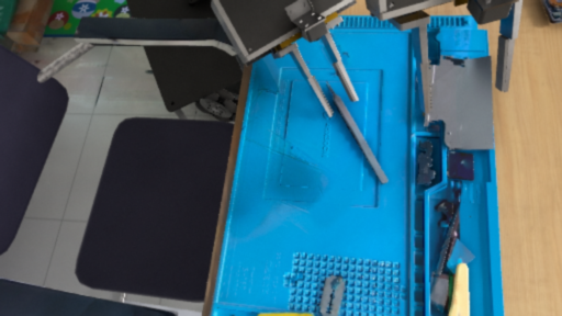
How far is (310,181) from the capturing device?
501mm

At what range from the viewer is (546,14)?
1.779 feet

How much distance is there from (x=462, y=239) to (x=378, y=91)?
209 millimetres

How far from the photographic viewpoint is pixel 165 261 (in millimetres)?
786

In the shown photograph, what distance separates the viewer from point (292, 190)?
0.500 metres

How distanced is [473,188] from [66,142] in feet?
4.659

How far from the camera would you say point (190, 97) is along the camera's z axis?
1.059 m

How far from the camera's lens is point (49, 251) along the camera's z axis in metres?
1.327

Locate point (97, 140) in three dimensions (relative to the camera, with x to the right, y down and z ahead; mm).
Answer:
(-656, -61, 1459)

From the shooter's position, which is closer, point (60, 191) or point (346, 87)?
point (346, 87)

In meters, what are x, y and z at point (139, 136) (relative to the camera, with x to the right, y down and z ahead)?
(-0.310, -0.047, 0.898)

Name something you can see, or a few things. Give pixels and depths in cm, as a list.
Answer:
- grey tweezers [367,150]: 49.9 cm
- black speaker assembly [426,179]: 47.3 cm
- dark square [464,169]: 46.9 cm
- metal shield plate [454,102]: 49.8 cm
- cream tool handle [457,307]: 41.4 cm
- razor blade [333,280]: 45.1 cm

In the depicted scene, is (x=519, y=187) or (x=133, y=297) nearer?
(x=519, y=187)

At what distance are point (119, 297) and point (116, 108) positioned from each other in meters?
0.670

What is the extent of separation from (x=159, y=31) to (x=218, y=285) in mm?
480

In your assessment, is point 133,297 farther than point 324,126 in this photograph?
Yes

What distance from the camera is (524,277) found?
1.413ft

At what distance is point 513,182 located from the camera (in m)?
0.468
